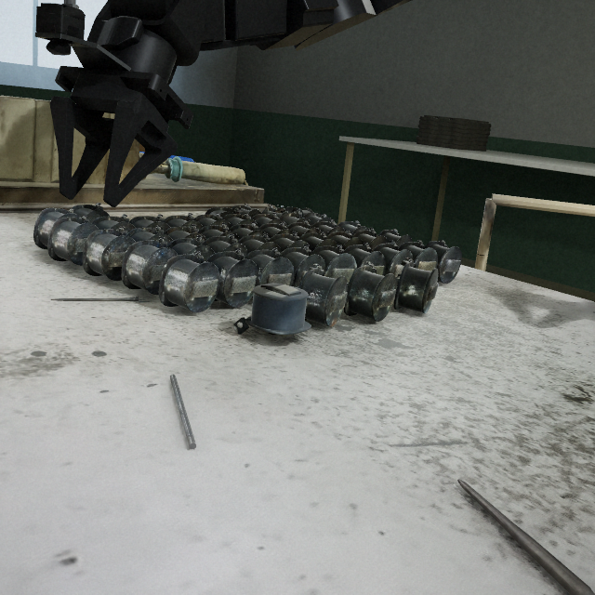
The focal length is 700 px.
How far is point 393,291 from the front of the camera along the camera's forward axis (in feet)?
1.485

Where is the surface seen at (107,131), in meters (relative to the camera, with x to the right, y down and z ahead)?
(-0.168, -0.146, 0.620)

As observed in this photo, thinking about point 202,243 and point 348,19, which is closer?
point 202,243

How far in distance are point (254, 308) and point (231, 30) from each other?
395mm

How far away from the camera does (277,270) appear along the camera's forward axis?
1.520ft

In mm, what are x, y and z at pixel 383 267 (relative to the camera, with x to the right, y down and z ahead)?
(65, -23, 530)

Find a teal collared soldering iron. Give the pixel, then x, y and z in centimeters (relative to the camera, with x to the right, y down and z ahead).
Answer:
[208, 175], at (-11.8, -16.2, 93.4)

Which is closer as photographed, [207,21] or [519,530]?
[519,530]

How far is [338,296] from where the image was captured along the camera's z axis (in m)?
0.422

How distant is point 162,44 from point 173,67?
0.039m

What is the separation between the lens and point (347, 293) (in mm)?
436

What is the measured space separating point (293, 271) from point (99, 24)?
0.955 feet

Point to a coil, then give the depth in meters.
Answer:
(272, 306), 0.383 meters

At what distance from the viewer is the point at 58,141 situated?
0.576m

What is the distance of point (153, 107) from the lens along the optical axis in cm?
56.2

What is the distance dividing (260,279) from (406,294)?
100mm

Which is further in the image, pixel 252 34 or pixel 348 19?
pixel 348 19

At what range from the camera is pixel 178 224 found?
1.870 ft

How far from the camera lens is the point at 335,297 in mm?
419
